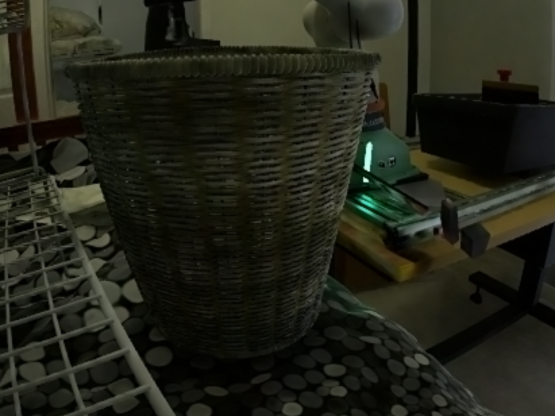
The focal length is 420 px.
* **farther item, the surface at (66, 197) vs the woven wicker basket at pixel (238, 103):** The surface at (66, 197).
* **camera range to the surface at (165, 123):** 26.4 centimeters.
* **nearer the camera, the surface at (515, 412) or the surface at (408, 165):** The surface at (408, 165).
